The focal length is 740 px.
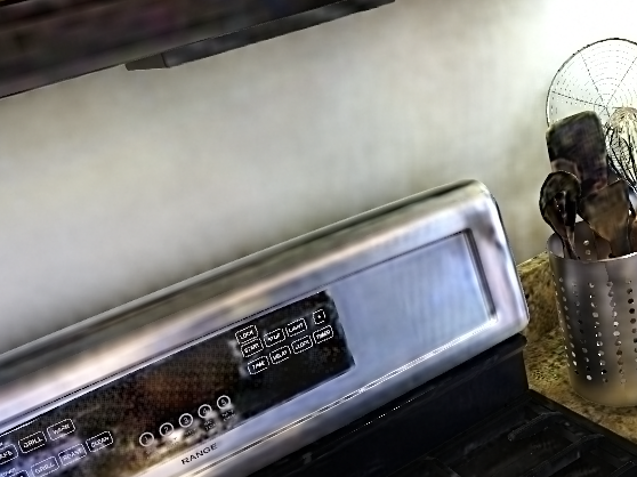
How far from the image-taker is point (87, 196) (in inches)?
28.81

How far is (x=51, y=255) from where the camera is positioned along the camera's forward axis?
2.387 feet

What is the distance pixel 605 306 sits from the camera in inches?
29.68

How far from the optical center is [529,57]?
0.925 metres

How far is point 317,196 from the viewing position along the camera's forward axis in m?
0.836

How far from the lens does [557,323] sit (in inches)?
38.94

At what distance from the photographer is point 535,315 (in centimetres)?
96.9

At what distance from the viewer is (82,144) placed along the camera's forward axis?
722 millimetres

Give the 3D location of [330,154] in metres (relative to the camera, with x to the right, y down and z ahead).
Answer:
(0.014, -0.093, 0.833)

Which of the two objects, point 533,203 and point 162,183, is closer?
point 162,183

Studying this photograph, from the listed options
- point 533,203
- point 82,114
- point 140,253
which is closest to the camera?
point 82,114

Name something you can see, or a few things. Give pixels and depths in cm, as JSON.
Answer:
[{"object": "wooden spatula", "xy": [601, 210], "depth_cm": 78.2}, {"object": "dark kitchen utensil", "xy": [554, 204], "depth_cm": 76.3}]

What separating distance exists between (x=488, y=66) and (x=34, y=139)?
52.1 cm

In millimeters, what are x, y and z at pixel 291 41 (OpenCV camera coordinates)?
(-28, -207, 791)

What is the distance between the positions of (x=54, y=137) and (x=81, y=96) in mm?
46

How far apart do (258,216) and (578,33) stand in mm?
488

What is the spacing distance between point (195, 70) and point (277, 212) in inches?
6.78

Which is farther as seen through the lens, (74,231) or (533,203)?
(533,203)
